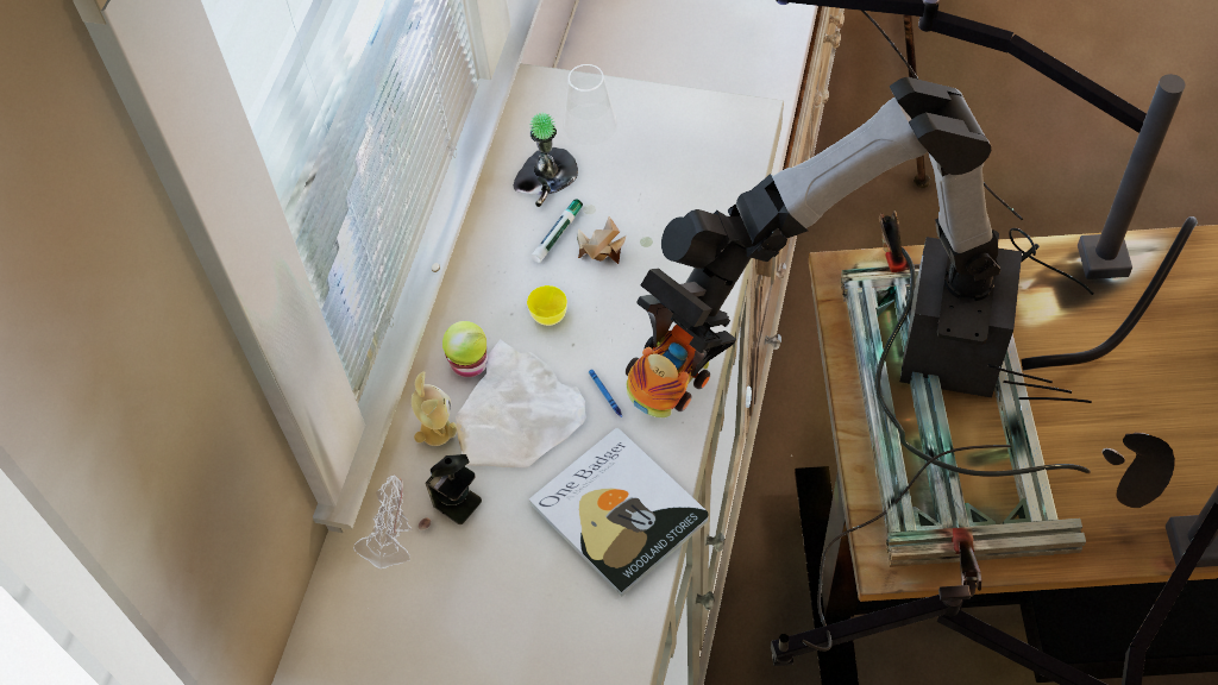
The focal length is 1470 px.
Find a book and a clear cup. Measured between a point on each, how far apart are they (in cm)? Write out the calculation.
Book: at (616, 530), depth ~ 193.7 cm
Clear cup: at (591, 106), depth ~ 225.8 cm
Offset in the image plane ~ 61.0 cm
Depth offset = 225.8 - 193.7 = 32.1 cm
Total distance = sqrt(offset in the image plane**2 + depth offset**2) = sqrt(61.0**2 + 32.1**2) = 68.9 cm
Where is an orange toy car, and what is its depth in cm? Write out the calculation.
Location: (653, 376)
Edge pixels: (642, 353), (692, 395)
Size in the image = sqrt((692 - 642)**2 + (395 - 353)**2) = 65 px
True size ~ 8.8 cm
Depth = focal length * true size / size in the image = 1470 * 8.8 / 65 = 199.0 cm
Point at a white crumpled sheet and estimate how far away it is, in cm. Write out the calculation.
Location: (533, 412)
Edge pixels: (471, 393), (562, 441)
Size in the image = sqrt((562 - 471)**2 + (441 - 393)**2) = 103 px
True size ~ 14.2 cm
Depth = focal length * true size / size in the image = 1470 * 14.2 / 103 = 202.7 cm
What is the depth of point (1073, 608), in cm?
273.1
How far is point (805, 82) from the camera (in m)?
2.798
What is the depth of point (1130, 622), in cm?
271.0
